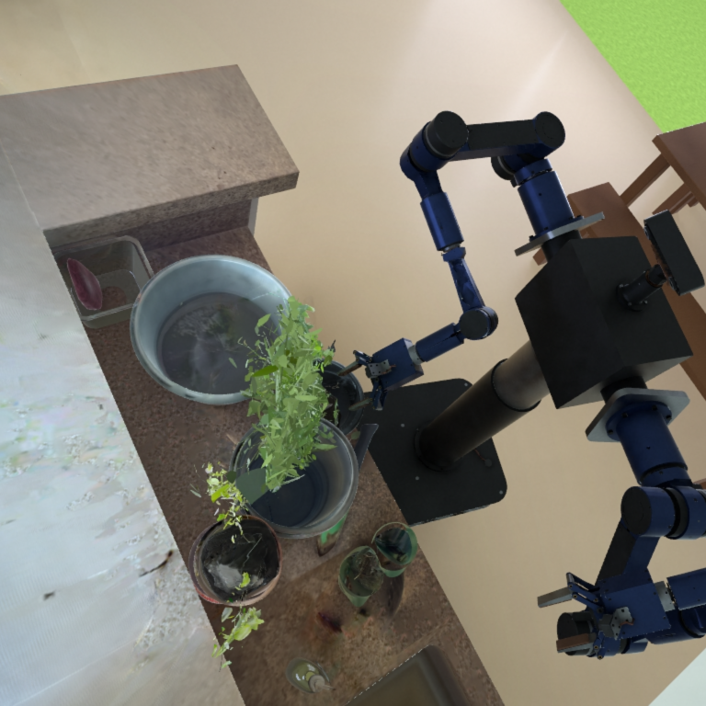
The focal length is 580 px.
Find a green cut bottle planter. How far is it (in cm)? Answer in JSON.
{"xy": [358, 585], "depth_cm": 126.1}
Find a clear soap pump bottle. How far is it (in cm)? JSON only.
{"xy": [302, 671], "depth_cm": 113.7}
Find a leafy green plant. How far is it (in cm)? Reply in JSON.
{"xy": [291, 423], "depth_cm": 90.4}
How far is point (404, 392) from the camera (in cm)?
214.1
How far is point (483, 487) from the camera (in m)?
2.079
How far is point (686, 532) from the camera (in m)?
0.995
